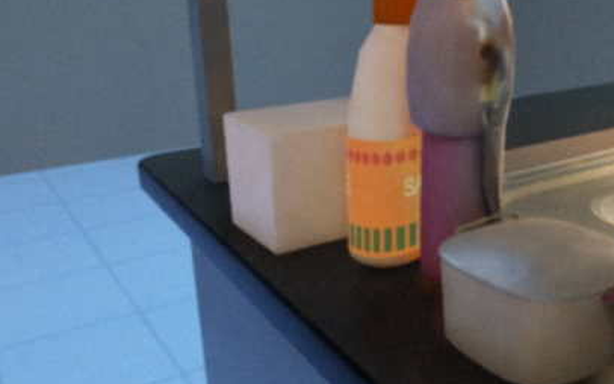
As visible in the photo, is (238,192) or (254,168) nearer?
(254,168)

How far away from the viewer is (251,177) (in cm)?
58.9

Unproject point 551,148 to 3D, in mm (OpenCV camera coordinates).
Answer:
(282, -50, 806)

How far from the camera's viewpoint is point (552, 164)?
726 millimetres

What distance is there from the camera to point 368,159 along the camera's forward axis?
0.517 metres

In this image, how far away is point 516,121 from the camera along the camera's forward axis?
991 millimetres

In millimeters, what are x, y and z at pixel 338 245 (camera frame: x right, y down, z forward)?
(26, 45, 593)

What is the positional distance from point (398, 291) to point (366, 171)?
0.090m

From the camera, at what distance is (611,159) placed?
2.414 feet

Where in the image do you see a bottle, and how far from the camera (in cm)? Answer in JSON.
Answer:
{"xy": [471, 114], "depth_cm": 45.3}

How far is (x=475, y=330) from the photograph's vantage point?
0.397 metres

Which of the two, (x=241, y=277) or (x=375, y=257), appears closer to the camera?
(x=375, y=257)

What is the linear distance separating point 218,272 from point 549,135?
1.498 feet

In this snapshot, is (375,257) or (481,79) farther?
(375,257)

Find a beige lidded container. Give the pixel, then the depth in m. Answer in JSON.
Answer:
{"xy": [539, 351], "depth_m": 0.367}

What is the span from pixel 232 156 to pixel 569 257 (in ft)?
1.046

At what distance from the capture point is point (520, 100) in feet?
3.701

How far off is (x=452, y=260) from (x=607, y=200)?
0.302 metres

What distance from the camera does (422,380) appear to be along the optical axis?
398mm
